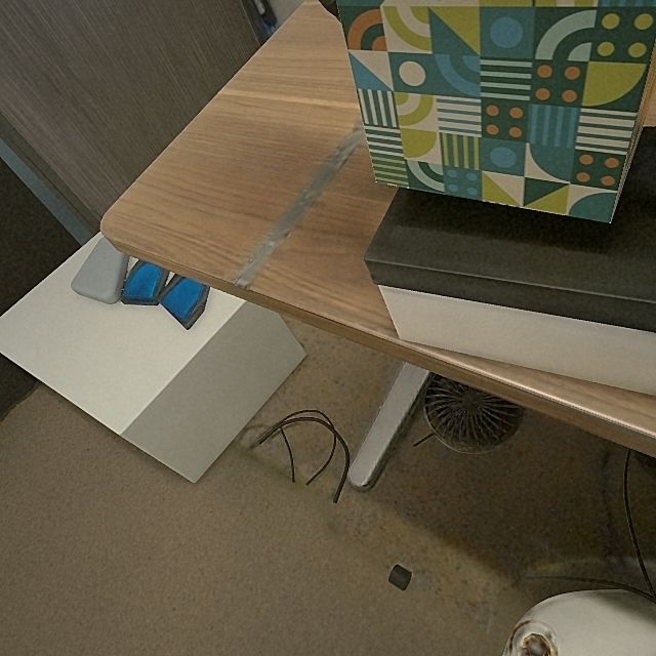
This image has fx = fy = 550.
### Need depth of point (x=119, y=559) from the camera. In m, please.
That's 1.33 metres.

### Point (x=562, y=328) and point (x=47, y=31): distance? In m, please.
Approximately 1.75 metres.

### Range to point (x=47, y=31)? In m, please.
1.54 metres, roughly.

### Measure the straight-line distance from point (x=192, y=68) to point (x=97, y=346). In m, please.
1.15 metres

